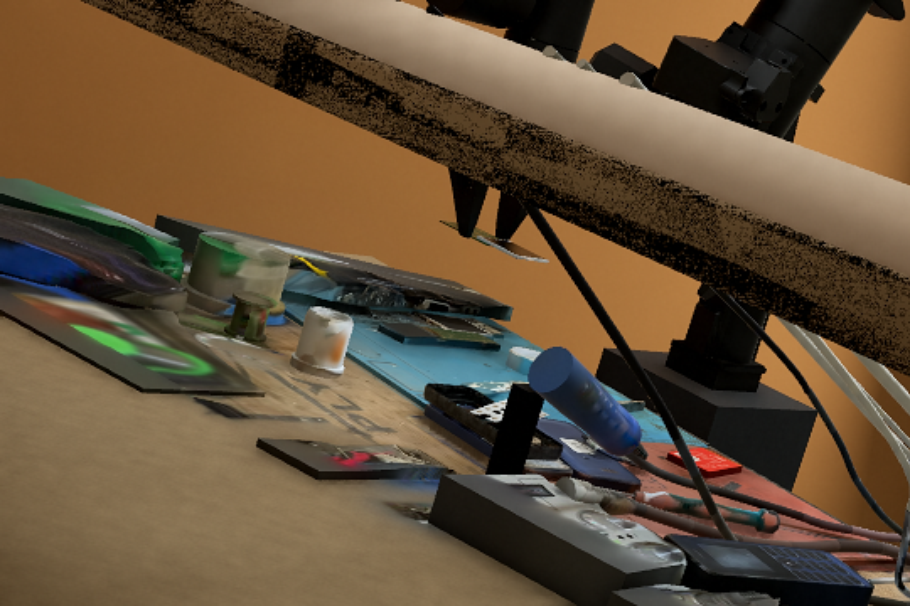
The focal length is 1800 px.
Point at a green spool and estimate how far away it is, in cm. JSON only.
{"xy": [255, 324], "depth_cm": 125.0}
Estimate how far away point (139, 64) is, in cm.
175.3
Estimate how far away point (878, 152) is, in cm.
259.9
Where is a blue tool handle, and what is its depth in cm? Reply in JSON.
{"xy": [607, 413], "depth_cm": 107.5}
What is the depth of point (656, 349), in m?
2.42
